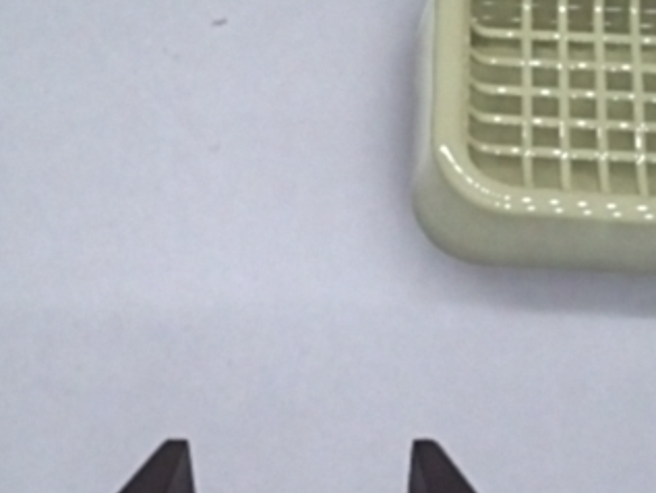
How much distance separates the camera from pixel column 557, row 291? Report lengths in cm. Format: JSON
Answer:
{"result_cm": 21.9}
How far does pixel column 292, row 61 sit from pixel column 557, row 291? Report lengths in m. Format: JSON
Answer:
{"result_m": 0.101}
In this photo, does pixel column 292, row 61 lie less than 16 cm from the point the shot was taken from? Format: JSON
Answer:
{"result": false}
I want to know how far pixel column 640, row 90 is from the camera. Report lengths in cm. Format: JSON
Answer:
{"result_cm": 22.2}
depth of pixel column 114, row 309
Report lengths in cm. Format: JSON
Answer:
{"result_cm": 21.6}
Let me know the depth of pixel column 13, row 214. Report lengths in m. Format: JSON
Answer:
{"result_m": 0.226}
